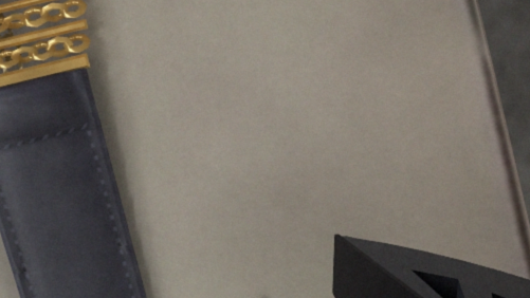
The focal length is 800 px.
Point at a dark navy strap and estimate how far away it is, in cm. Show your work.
Location: (25, 151)
Edge pixels: (5, 248), (125, 218)
Apparent size = sqrt((125 - 5)^2 + (248 - 218)^2) = 124 px
Actual size: about 3.3 cm
Distance from the camera = focal length * actual size / apparent size = 800 * 3.3 / 124 = 21.3 cm
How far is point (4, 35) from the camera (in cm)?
20.5
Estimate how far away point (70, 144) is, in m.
0.206
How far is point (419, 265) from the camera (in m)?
0.105
